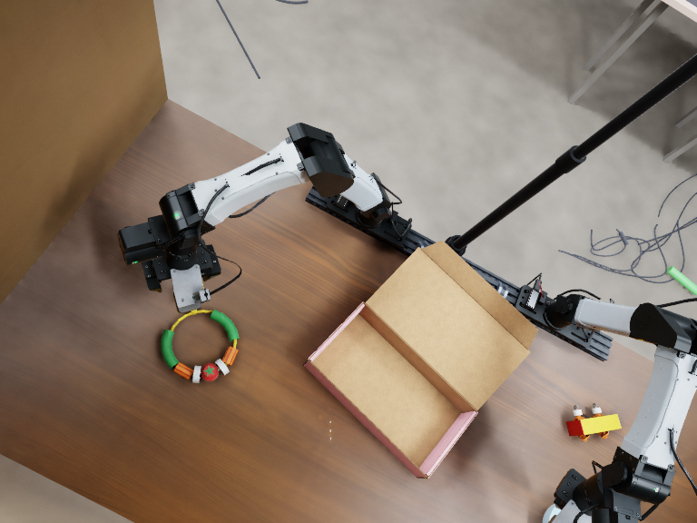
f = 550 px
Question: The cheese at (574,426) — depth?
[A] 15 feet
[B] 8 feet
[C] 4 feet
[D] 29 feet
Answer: C

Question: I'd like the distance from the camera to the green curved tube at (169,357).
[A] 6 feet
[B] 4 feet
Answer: B

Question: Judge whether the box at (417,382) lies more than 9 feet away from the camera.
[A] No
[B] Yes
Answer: A

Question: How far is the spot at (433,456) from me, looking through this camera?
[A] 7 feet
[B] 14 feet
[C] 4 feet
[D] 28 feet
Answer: C

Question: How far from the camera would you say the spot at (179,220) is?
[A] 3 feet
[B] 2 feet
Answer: A

